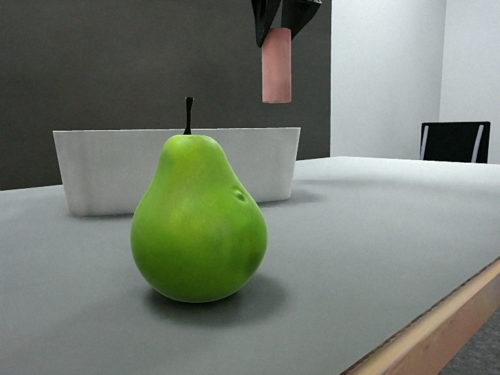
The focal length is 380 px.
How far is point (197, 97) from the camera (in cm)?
83.1
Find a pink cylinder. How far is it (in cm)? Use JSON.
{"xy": [275, 45], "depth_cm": 55.7}
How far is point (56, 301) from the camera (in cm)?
19.8
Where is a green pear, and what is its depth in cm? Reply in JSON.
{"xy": [179, 237], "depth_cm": 17.0}
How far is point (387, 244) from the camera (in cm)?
28.6
